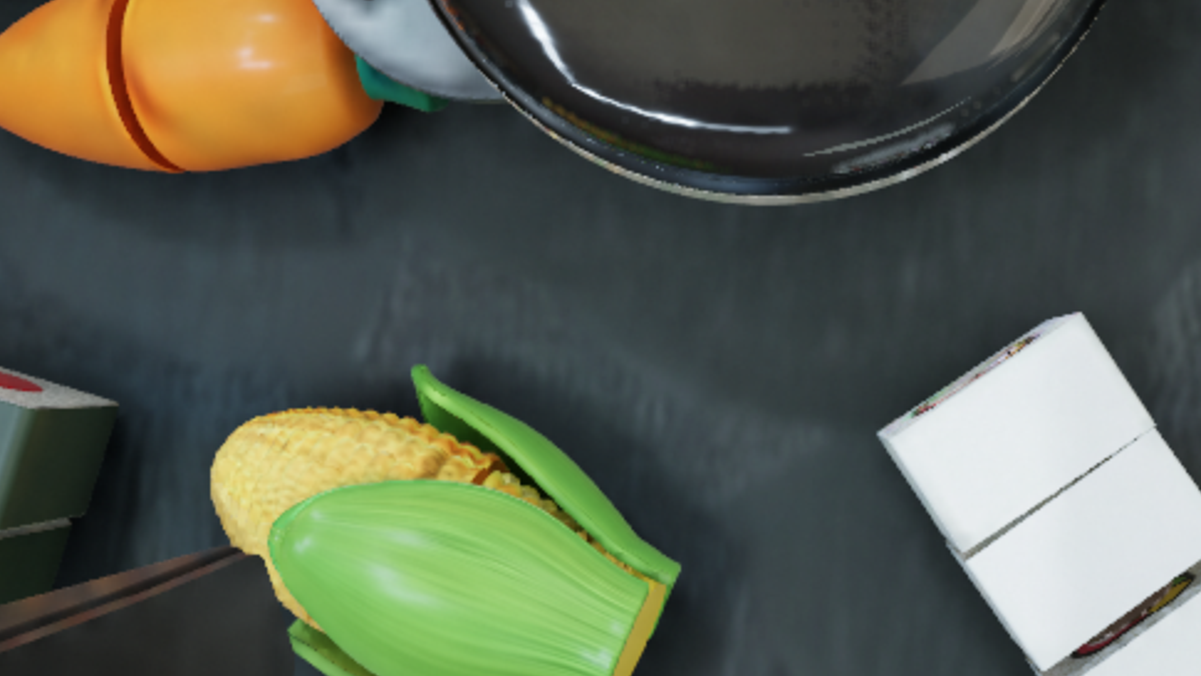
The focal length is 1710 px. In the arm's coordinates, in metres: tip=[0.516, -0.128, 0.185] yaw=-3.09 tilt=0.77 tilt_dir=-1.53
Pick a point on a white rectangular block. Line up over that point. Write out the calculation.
White rectangular block: pixel (1063, 568)
Going straight down, the gripper lands at: (792, 463)
Error right in the image ≈ 0.042 m
Error up in the image ≈ -0.015 m
Image right, in the arm's axes = (cos(yaw), sin(yaw)) = (cos(-3.09), sin(-3.09)) = (-0.999, -0.052)
Image up, in the arm's axes = (-sin(yaw), cos(yaw)) = (0.052, -0.999)
Move = error right × image right + error up × image up = 0.042 × (-0.999, -0.052) + (-0.015) × (0.052, -0.999) = (-0.043, 0.013) m
New position = tip + move = (0.516, -0.128) + (-0.043, 0.013) = (0.473, -0.115) m
Distance to move = √((-0.043)² + 0.013²) = 0.045 m
Lined up to begin with (within 0.02 m)? 0.045 ≥ 0.02, so no
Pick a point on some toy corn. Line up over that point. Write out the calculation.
Toy corn: pixel (541, 612)
Going straight down, the gripper lands at: (792, 463)
Error right in the image ≈ -0.038 m
Error up in the image ≈ -0.021 m
Image right, in the arm's axes = (cos(yaw), sin(yaw)) = (cos(-3.09), sin(-3.09)) = (-0.999, -0.052)
Image up, in the arm's axes = (-sin(yaw), cos(yaw)) = (0.052, -0.999)
Move = error right × image right + error up × image up = -0.038 × (-0.999, -0.052) + (-0.021) × (0.052, -0.999) = (0.037, 0.023) m
New position = tip + move = (0.516, -0.128) + (0.037, 0.023) = (0.553, -0.105) m
Distance to move = √(0.037² + 0.023²) = 0.044 m
Lined up to begin with (within 0.02 m)? 0.044 ≥ 0.02, so no
